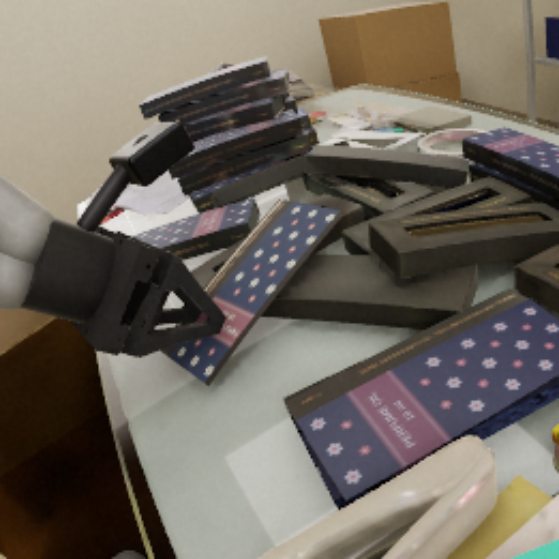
Check whether the distance from the camera to the cream stapler at [345, 547] exceeds 10 cm. Answer: yes
Check whether the distance from the camera to the spot at [405, 420] exceeds 54 cm. Answer: no
Check whether the distance from the camera to the spot at [82, 260] exceeds 42 cm. Answer: no
